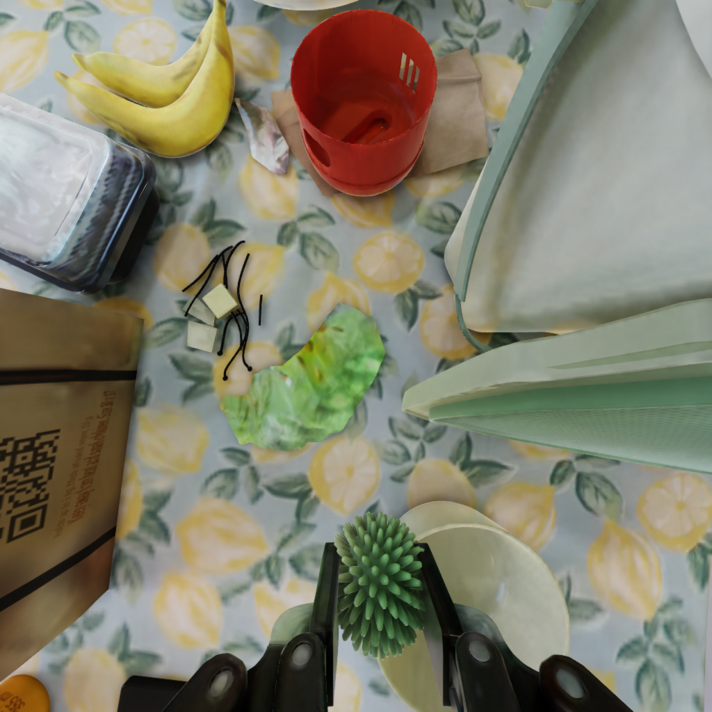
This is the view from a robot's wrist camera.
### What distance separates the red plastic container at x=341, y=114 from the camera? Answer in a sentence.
The red plastic container at x=341, y=114 has a depth from the camera of 25.4 cm.

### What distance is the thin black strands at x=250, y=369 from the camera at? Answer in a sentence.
The camera is separated from the thin black strands at x=250, y=369 by 25.7 cm.

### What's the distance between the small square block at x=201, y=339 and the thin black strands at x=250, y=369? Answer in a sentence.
Between the small square block at x=201, y=339 and the thin black strands at x=250, y=369, the distance is 6.2 cm.

